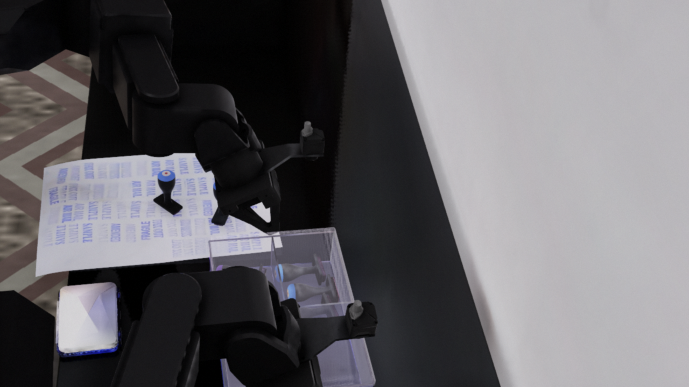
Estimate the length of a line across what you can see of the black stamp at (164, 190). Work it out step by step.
True size ≈ 6.0 cm
Edges: (160, 171), (170, 213)
Size in the image = sqrt((170 - 160)^2 + (213 - 171)^2) = 43 px
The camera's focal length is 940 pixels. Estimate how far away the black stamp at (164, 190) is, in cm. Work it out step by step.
Distance = focal length * true size / size in the image = 940 * 6.0 / 43 = 131.2 cm
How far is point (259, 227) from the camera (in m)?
1.13
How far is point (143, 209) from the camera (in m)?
1.24
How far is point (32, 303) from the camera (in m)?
1.41
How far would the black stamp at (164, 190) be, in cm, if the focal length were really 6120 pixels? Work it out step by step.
Distance = focal length * true size / size in the image = 6120 * 6.0 / 43 = 854.0 cm
